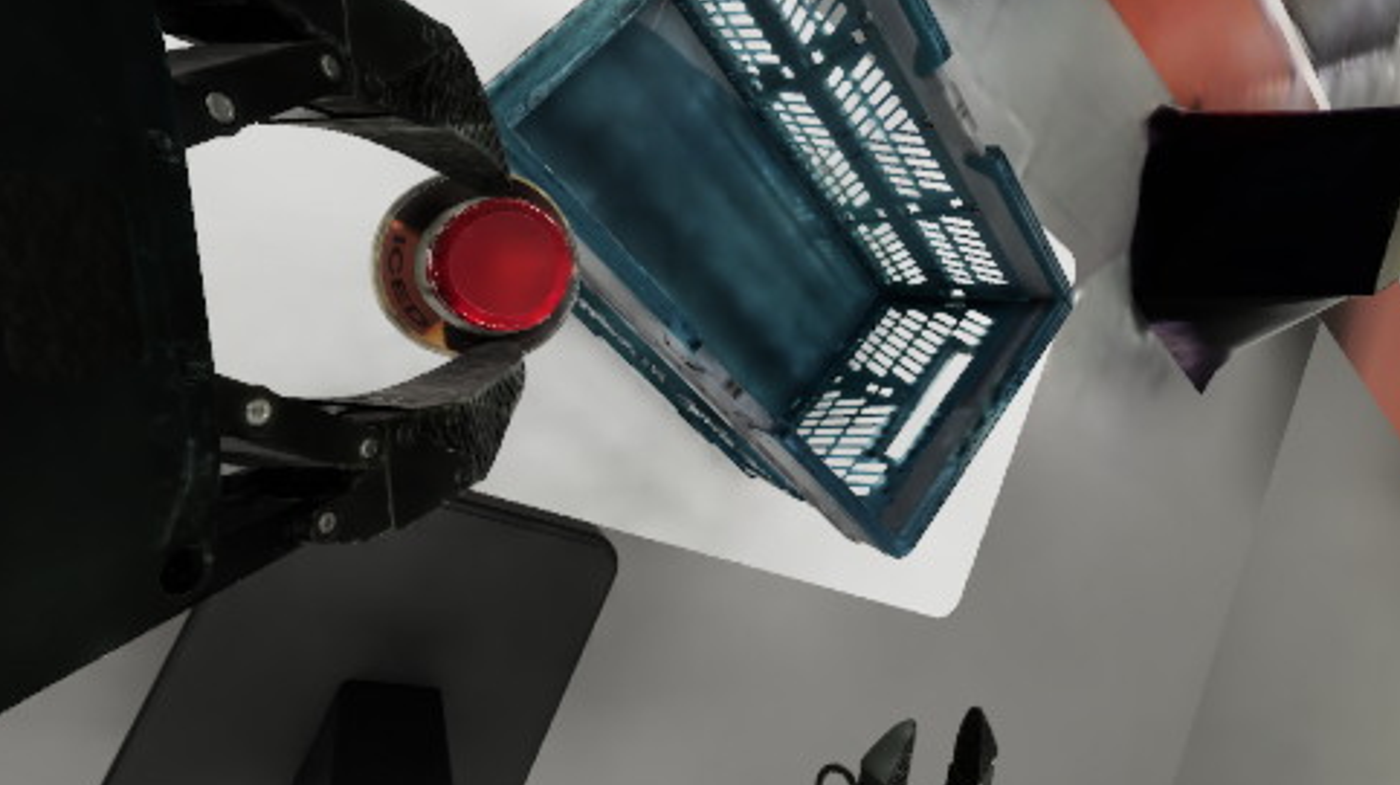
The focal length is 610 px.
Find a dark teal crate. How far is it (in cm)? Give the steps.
Pixel: (584, 114)
Endpoints: (582, 323), (976, 123)
Apparent size = sqrt((976 - 582)^2 + (323 - 123)^2) = 442 px
Actual size ≈ 37.7 cm
Depth = focal length * actual size / apparent size = 610 * 37.7 / 442 = 52.0 cm
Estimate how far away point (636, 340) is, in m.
0.491
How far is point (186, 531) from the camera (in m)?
0.069
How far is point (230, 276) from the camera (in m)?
0.449
